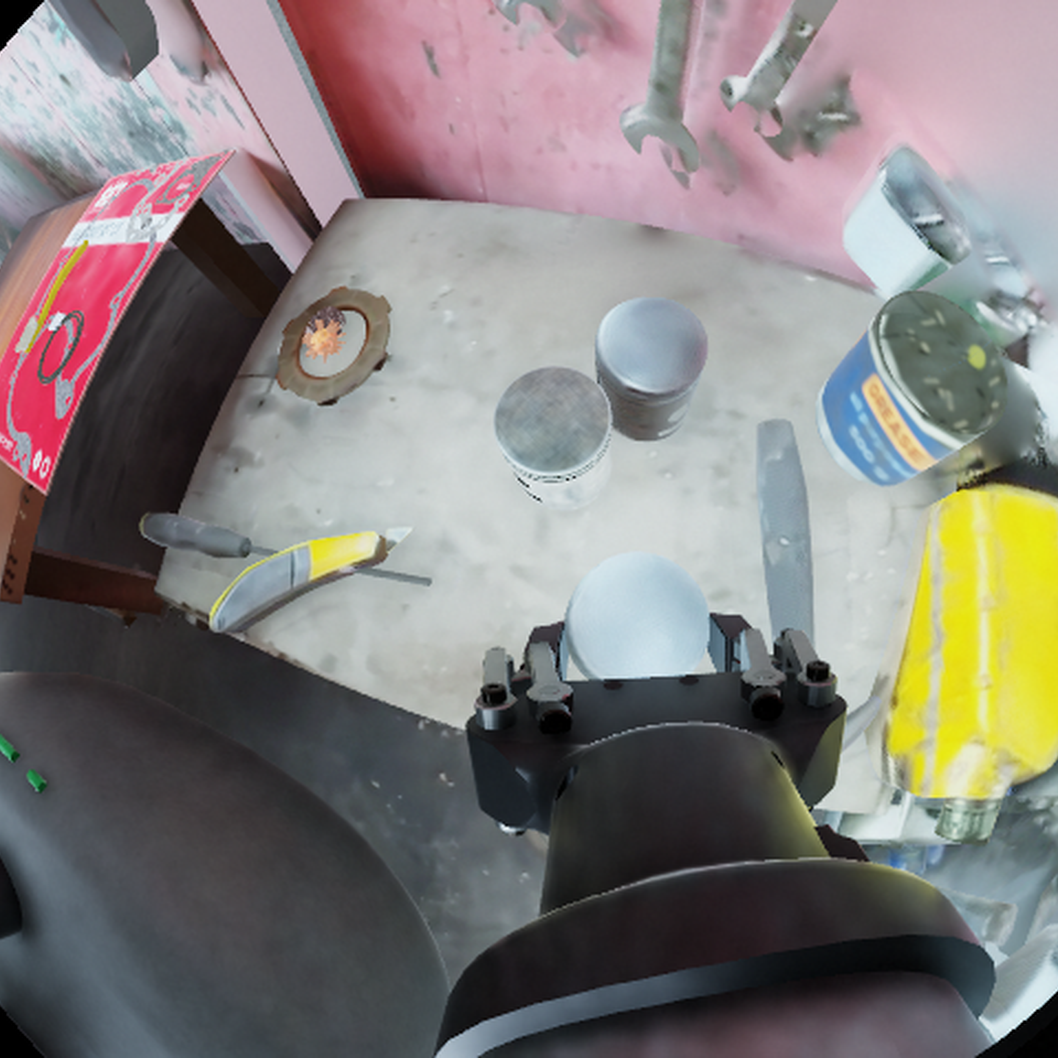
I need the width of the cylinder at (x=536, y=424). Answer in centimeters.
Probably around 5.3 cm.
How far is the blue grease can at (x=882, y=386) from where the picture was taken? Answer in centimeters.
Its depth is about 23.1 cm.
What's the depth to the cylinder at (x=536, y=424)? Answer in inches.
The camera is 9.4 in from the cylinder at (x=536, y=424).
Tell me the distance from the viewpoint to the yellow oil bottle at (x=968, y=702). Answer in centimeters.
24.5 cm or so.
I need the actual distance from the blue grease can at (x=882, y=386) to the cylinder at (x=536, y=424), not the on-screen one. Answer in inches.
My estimate is 6.7 in.
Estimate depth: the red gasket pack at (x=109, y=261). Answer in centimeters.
The depth is 25.9 cm.
